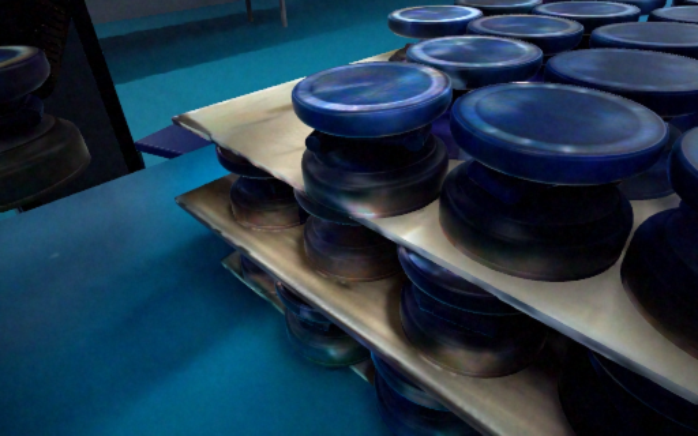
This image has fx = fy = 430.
Distance from the point at (x=124, y=364) to the beige sheet at (x=619, y=334)? -> I'd say 22.6 centimetres.
Please verify whether the lens is less than 60 centimetres from the point at (x=196, y=243). Reply YES or NO. -> YES.
Depth estimate for the beige sheet at (x=619, y=334), please. -> That's 11.4 centimetres.
Next: depth of the point at (x=179, y=244) minus depth of the point at (x=92, y=402). -> The point at (x=179, y=244) is 10.4 centimetres farther back.
Depth to the point at (x=124, y=364), please. -> That's 22.8 centimetres.
does the point at (x=363, y=256) sit closer to the lens than the point at (x=405, y=224) does
Reply YES or NO. -> NO.
